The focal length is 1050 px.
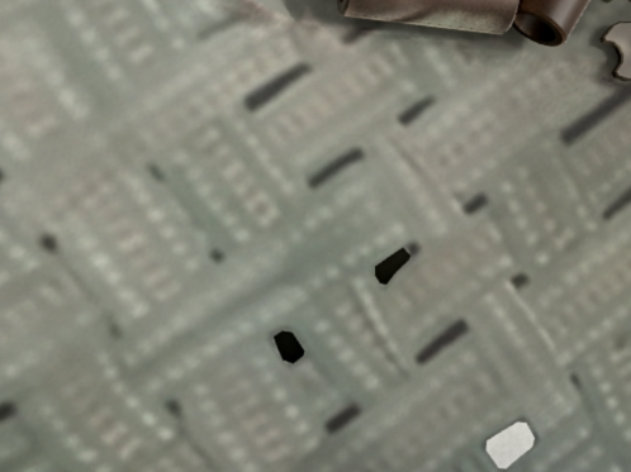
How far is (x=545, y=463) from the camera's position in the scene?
16.05 inches

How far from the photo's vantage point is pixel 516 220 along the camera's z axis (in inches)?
16.10

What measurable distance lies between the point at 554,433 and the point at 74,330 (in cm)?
18.7

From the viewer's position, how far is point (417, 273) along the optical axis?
40.2 centimetres

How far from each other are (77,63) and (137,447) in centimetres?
13.7

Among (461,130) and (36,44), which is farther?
(461,130)

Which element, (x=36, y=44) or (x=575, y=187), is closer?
(x=36, y=44)

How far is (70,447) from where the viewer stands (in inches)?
14.53

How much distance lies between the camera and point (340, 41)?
398mm

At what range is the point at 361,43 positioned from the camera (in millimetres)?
400

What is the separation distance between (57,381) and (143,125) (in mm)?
95

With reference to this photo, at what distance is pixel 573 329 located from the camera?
41.2 centimetres

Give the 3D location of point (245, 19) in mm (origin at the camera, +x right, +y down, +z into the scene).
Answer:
(-26, -79, 386)

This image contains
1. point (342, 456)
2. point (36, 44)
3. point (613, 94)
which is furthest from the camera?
point (613, 94)

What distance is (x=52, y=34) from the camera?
36.8 centimetres

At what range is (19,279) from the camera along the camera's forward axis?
14.48 inches

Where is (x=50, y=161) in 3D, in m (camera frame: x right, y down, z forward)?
(-0.092, -0.026, 0.370)

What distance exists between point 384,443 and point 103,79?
0.552ft

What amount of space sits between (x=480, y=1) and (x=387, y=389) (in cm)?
14.8

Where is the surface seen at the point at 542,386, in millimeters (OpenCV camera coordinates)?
(89, 59, 407)

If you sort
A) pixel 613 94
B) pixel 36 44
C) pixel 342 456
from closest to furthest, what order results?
1. pixel 36 44
2. pixel 342 456
3. pixel 613 94

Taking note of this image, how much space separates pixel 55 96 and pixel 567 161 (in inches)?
7.71
